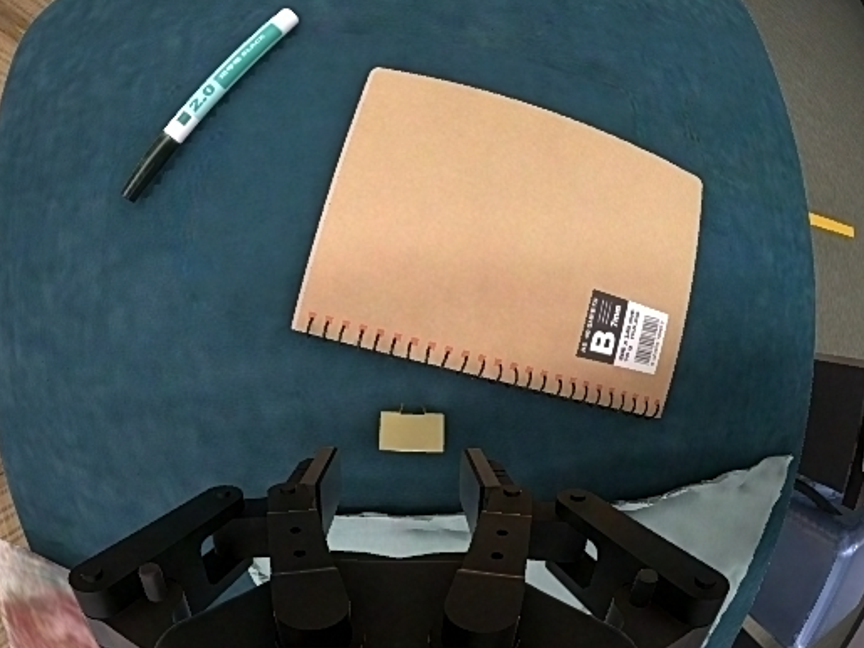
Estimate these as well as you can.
Please say if the brown spiral notebook @ (510, 219) is on the left or right of the tool.
(a) right
(b) left
(a)

What distance along the pointing axis separates the jaws from the gold binder clip @ (398, 433)?
(a) 49 mm
(b) 100 mm
(c) 24 mm
(a)

What 3D move, in the hand's own frame, puts the fingertips on the surface at (93, 543)?
(a) 236 mm to the left, 109 mm up and 56 mm forward
(b) 236 mm to the left, 109 mm down and 56 mm forward
(c) 236 mm to the right, 109 mm up and 56 mm forward
(d) 236 mm to the right, 109 mm down and 56 mm forward
(b)

The gripper tips — how far from the surface at (530, 64)?
(a) 454 mm
(b) 231 mm
(b)

In this picture, the surface at (546, 454) is left of the gripper or right?
(a) left
(b) right
(b)

What's the depth to the brown spiral notebook @ (510, 219)?
(a) 111 mm
(b) 187 mm
(b)

